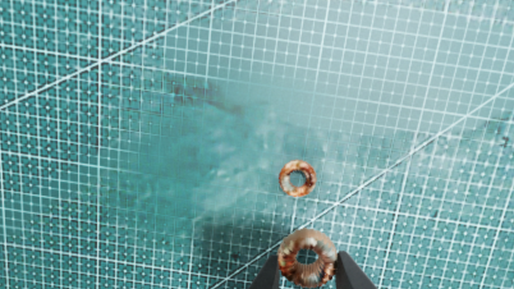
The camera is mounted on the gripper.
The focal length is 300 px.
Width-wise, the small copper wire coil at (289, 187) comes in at 0.017 meters.
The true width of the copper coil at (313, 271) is 0.020 meters.
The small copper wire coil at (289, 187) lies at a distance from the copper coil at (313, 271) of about 0.046 meters.
